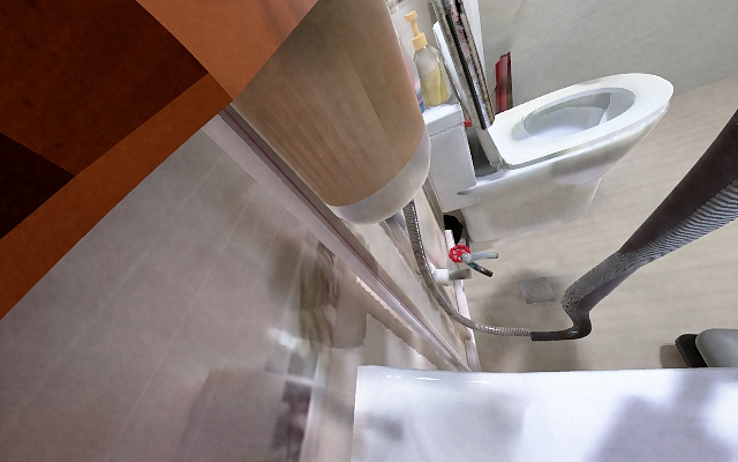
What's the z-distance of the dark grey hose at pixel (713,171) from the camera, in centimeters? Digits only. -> 6.7
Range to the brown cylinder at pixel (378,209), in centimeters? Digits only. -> 10.5
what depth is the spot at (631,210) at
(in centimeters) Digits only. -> 96.5
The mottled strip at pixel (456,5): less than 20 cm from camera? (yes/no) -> Yes.
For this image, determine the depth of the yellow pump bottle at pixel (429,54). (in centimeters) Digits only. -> 64.5
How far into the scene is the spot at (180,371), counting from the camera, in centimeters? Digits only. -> 10.2
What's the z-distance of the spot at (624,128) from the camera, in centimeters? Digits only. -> 70.9
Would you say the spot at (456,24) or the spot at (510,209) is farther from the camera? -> spot at (510,209)
